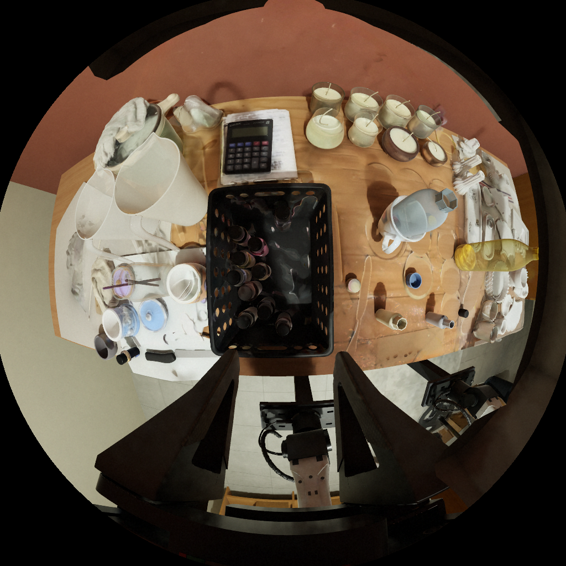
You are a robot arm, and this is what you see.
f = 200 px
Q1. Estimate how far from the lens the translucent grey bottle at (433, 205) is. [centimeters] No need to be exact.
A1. approximately 19 centimeters

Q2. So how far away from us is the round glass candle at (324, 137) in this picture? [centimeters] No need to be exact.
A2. approximately 32 centimeters

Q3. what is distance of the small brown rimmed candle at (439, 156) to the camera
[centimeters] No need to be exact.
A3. approximately 33 centimeters

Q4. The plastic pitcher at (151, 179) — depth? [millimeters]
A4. approximately 280 millimeters

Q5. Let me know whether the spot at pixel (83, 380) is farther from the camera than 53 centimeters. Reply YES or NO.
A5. YES

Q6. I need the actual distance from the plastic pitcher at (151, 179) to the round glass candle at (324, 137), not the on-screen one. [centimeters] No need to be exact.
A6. approximately 34 centimeters

